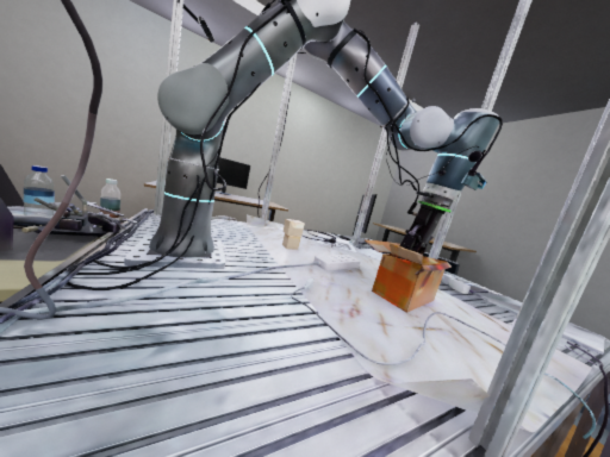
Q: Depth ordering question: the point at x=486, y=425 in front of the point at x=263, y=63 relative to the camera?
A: Yes
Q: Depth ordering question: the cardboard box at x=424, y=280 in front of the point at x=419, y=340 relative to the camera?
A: No
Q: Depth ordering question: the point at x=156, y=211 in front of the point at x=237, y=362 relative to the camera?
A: No
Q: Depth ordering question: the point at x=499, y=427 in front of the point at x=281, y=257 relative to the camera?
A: Yes
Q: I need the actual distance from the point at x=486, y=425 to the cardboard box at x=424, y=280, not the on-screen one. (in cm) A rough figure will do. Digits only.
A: 35
